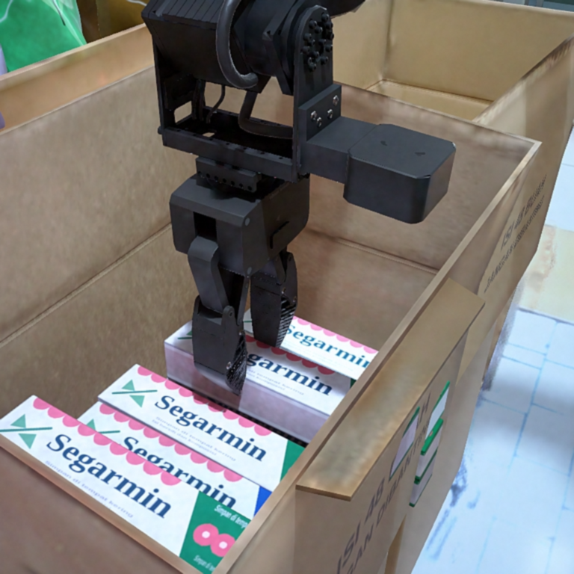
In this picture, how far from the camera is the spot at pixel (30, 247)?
49.7 cm.
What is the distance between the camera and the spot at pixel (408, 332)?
32.8 cm.
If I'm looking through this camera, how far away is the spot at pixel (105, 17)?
59.3 cm.
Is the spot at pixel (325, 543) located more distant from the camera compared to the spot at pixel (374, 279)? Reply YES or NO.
NO.
